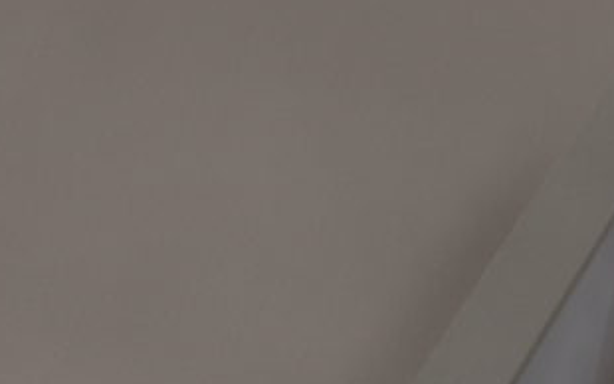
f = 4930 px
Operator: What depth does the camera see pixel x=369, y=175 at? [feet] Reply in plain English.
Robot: Pixel x=369, y=175 is at a depth of 16.4ft.
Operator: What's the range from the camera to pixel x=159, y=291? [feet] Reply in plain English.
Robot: The camera sees pixel x=159, y=291 at a depth of 15.4ft.
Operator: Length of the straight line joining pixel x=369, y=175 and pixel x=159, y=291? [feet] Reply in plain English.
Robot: The 3D distance between pixel x=369, y=175 and pixel x=159, y=291 comes to 1.2ft.
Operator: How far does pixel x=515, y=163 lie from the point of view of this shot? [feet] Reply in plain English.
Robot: From the viewpoint of this photo, pixel x=515, y=163 is 16.6ft away.
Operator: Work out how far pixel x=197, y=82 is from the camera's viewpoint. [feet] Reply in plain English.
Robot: The distance from the camera to pixel x=197, y=82 is 16.8ft.
